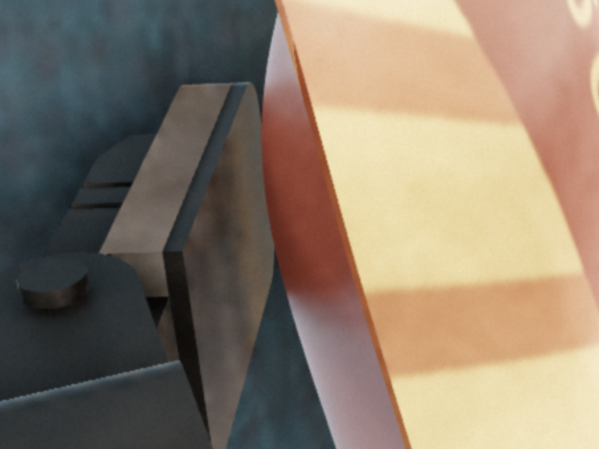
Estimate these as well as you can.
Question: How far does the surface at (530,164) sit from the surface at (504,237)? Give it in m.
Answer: 0.009 m

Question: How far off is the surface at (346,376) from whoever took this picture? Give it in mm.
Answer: 140 mm

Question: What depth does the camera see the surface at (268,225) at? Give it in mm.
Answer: 160 mm

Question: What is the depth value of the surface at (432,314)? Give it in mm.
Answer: 131 mm

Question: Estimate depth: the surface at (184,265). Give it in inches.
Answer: 4.8 in

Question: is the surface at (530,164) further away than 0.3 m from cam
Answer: nope

